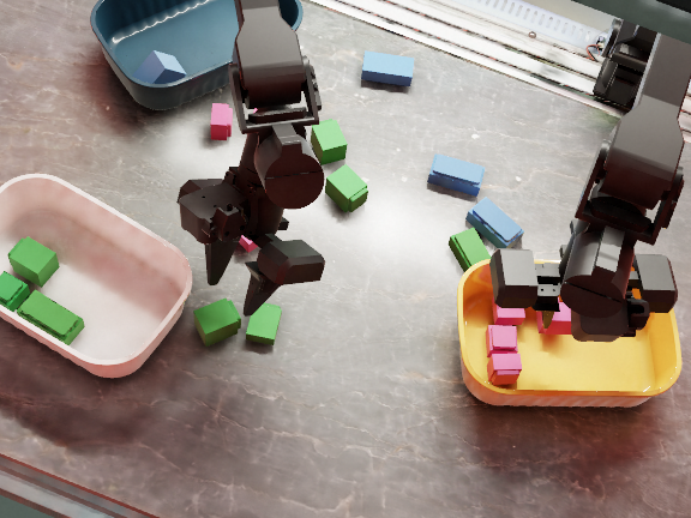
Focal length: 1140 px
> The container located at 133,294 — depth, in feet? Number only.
4.2
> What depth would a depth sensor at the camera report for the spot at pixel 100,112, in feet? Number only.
4.6
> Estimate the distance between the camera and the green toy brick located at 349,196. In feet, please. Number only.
4.4
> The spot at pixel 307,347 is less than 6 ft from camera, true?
yes
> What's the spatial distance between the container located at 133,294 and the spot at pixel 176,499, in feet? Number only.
0.8
